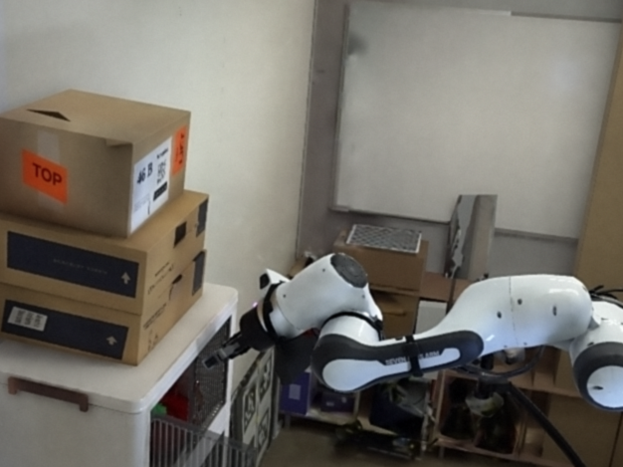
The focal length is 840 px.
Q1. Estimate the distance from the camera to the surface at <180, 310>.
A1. 1.51 meters.

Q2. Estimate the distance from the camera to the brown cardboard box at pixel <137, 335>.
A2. 1.32 meters.

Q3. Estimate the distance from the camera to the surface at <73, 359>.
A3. 1.34 meters.

